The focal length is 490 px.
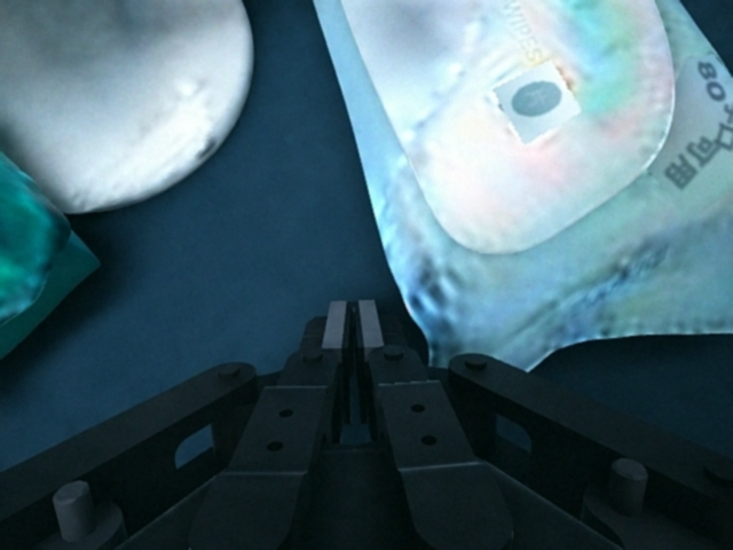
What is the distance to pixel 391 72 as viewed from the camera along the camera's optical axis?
13.9cm

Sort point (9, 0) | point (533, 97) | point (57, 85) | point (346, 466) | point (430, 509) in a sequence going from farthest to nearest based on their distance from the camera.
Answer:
point (57, 85), point (9, 0), point (533, 97), point (346, 466), point (430, 509)

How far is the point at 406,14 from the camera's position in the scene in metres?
0.143

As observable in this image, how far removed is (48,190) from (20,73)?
0.157 ft

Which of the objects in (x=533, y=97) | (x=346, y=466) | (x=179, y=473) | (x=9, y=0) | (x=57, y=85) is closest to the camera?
(x=346, y=466)

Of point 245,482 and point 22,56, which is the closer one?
point 245,482

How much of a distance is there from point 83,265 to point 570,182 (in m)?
0.175

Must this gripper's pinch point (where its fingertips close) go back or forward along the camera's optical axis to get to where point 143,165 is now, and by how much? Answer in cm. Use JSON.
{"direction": "forward", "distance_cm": 4.5}

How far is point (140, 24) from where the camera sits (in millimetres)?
191

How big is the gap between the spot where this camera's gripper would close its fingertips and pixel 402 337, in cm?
2.2

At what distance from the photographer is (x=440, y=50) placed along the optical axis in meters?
0.138

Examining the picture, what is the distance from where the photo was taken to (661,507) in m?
0.077

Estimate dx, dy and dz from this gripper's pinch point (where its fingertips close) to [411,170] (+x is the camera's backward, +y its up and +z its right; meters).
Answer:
(0.018, 0.049, 0.017)

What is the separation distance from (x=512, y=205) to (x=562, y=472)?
63mm

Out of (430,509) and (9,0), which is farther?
(9,0)

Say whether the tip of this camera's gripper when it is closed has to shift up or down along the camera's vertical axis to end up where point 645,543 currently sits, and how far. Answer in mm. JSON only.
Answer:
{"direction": "down", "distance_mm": 20}

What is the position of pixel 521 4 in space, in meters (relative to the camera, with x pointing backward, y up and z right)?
(-0.137, 0.075, 0.043)

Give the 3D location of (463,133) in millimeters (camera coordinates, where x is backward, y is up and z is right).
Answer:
(-131, 38, 26)

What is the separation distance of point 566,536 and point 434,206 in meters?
0.082

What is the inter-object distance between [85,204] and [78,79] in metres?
0.048

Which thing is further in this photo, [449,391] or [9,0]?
[9,0]

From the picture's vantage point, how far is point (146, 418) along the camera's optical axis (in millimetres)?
94

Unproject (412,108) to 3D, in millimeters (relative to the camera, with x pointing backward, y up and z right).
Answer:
(-135, 46, 13)

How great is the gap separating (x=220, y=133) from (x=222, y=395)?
0.442 feet

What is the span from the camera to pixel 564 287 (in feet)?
0.410

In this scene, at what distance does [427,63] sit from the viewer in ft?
0.452

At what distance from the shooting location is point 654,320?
0.139 m
